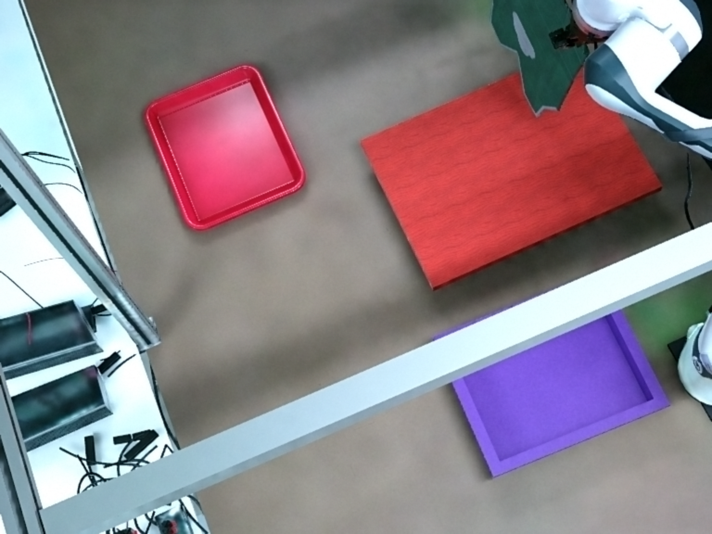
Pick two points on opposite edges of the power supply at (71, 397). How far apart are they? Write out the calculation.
Actual size ≈ 10.8 cm
Edge pixels: (62, 377), (84, 427)
Size in the image = √((84 - 62)² + (427 - 377)²) = 55 px
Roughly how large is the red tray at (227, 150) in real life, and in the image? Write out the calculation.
Actual size ≈ 27.0 cm
Edge pixels: (165, 171), (282, 122)
Size in the image = √((282 - 165)² + (171 - 122)²) = 127 px
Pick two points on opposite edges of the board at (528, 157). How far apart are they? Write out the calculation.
Actual size ≈ 49.8 cm
Edge pixels: (395, 216), (620, 117)
Size in the image = √((620 - 395)² + (216 - 117)²) = 246 px
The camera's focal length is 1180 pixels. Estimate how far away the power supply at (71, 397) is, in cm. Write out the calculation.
Distance from the camera = focal length · actual size / size in the image = 1180 · 10.8 / 55 = 231.7 cm
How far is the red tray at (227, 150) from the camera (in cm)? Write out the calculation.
Distance from the camera = focal length · actual size / size in the image = 1180 · 27.0 / 127 = 250.9 cm
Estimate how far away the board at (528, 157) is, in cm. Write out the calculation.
Distance from the camera = focal length · actual size / size in the image = 1180 · 49.8 / 246 = 238.9 cm
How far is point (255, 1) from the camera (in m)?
2.682
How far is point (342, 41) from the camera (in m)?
2.617
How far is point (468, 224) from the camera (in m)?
2.338
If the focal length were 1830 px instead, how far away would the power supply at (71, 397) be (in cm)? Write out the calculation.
Distance from the camera = focal length · actual size / size in the image = 1830 · 10.8 / 55 = 359.3 cm
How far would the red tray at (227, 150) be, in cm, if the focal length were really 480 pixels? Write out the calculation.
Distance from the camera = focal length · actual size / size in the image = 480 · 27.0 / 127 = 102.0 cm
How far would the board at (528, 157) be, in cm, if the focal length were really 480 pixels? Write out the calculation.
Distance from the camera = focal length · actual size / size in the image = 480 · 49.8 / 246 = 97.2 cm
